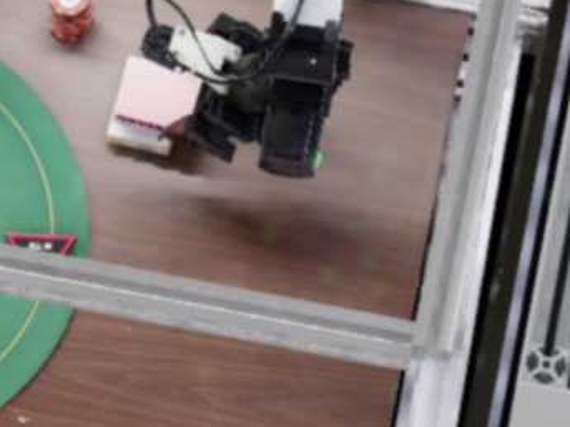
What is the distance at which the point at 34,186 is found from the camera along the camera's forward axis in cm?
420.9

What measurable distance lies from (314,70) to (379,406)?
373mm

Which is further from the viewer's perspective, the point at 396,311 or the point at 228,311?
the point at 396,311

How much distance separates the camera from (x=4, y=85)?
13.951ft

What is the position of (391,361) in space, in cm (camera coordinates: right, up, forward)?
(8.0, -11.1, 310.2)

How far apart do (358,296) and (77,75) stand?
1.233 ft

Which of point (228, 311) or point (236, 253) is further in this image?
point (236, 253)

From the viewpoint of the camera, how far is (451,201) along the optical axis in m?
3.096

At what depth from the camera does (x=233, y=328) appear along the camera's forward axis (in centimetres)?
309.9

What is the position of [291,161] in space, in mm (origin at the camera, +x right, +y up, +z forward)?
(6, 50, 4003)

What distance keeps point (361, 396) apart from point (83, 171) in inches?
14.57

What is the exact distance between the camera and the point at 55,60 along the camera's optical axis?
426.6cm

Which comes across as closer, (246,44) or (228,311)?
(228,311)

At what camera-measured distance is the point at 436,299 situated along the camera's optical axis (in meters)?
3.076

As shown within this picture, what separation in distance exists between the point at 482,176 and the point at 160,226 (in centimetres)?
112.8

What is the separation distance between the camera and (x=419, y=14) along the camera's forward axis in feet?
14.075

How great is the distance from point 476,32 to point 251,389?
3.438 feet

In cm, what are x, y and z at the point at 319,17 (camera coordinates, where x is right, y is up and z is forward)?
(3.3, 18.7, 394.2)

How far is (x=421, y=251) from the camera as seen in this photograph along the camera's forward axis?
4.188 metres

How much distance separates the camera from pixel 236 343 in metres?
4.150

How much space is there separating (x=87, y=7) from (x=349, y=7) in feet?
0.903
